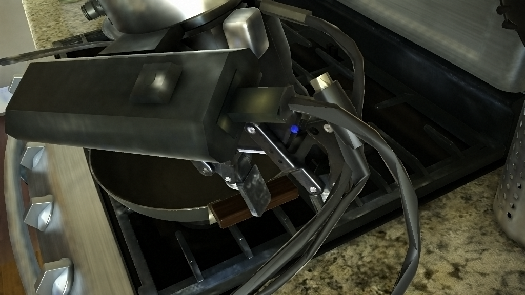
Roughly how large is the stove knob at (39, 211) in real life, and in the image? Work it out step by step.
Physical size ≈ 4.6 cm
Edge pixels: (32, 226), (48, 194)
Size in the image = √((48 − 32)² + (226 − 194)²) = 36 px
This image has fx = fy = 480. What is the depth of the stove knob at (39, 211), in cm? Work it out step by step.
Depth = focal length × physical size / size in the image = 480 × 4.6 / 36 = 61.3 cm
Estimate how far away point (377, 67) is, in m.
0.809
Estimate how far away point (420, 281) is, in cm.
51.0
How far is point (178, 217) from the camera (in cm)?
50.0
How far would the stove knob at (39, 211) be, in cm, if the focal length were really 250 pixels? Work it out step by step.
Depth = focal length × physical size / size in the image = 250 × 4.6 / 36 = 31.9 cm
